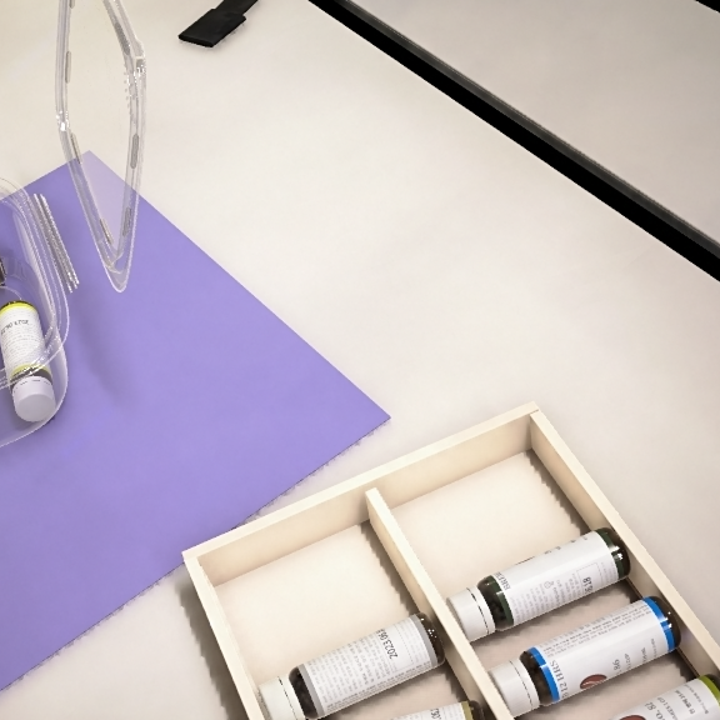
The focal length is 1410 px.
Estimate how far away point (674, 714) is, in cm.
54.1
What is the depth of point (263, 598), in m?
0.65
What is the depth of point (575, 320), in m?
0.73
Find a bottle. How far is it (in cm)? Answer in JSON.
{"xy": [345, 666], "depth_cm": 58.5}
